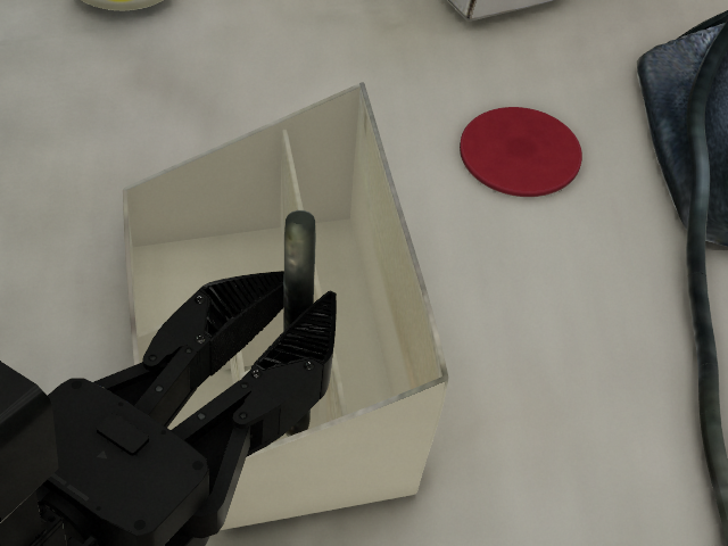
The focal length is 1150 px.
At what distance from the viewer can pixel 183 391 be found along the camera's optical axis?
0.53 meters

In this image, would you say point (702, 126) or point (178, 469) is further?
point (702, 126)

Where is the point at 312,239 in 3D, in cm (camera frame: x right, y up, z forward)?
(-2.4, 1.5, 52.7)

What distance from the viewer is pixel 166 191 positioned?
0.74 m

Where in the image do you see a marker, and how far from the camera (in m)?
[297,266], 0.537 m

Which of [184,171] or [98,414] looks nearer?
[98,414]

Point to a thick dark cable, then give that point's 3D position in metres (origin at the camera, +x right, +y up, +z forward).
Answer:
(712, 423), at (0.212, -0.092, 0.699)

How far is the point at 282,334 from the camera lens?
53.8 centimetres

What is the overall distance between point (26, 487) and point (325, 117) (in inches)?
15.47

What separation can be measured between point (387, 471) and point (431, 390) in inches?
3.25

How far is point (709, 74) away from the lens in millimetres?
842

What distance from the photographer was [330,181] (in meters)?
0.77

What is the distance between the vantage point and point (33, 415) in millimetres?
364

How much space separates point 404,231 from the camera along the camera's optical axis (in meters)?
0.63

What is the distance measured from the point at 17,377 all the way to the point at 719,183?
577 millimetres

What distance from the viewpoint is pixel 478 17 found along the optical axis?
3.108ft

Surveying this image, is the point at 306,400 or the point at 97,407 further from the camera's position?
the point at 306,400

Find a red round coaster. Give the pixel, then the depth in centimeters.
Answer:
(497, 159), 84.6 centimeters

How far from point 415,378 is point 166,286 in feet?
0.67

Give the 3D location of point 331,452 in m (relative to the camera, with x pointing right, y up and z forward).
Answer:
(-0.017, -0.095, 0.606)
